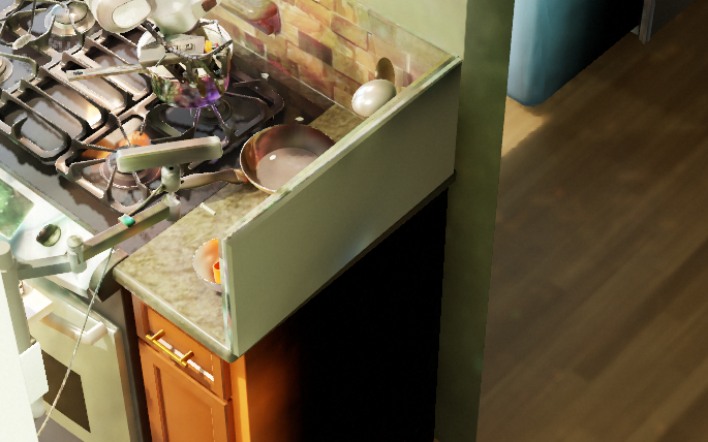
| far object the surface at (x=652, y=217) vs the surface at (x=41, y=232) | surface at (x=652, y=217) |
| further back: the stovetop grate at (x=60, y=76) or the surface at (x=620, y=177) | surface at (x=620, y=177) |
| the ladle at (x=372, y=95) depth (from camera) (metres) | 3.1 |
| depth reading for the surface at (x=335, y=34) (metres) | 3.4 |
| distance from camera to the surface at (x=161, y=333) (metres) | 3.2 |
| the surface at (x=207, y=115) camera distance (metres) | 3.5 |
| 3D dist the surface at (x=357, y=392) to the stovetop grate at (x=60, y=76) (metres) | 0.9 |
